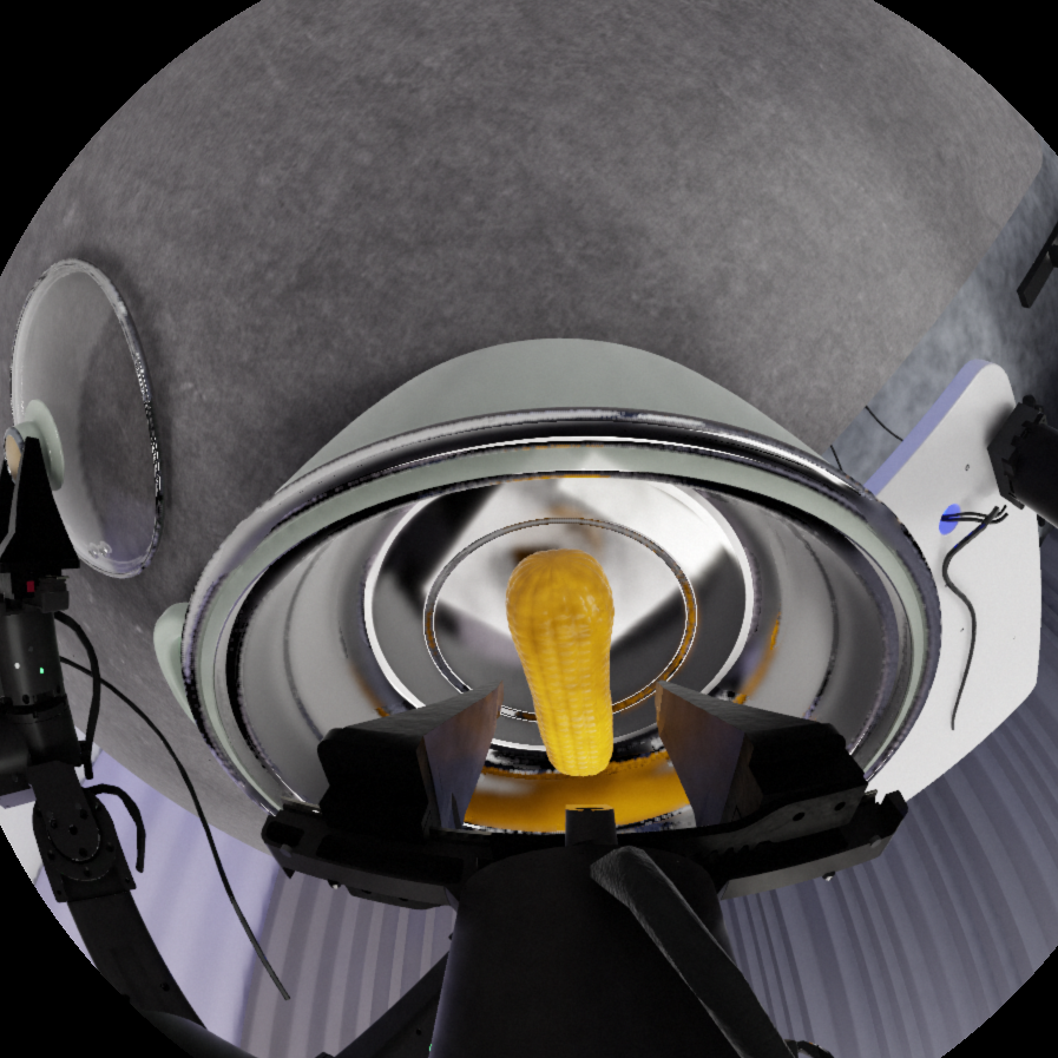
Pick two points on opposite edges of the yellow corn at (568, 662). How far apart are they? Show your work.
True size ≈ 3.2 cm
Endpoints: (523, 667), (609, 658)
Size in the image = sqrt((609 - 523)^2 + (667 - 658)^2) = 86 px
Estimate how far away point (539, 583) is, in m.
0.138
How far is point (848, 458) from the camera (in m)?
0.994
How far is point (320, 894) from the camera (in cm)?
95.2
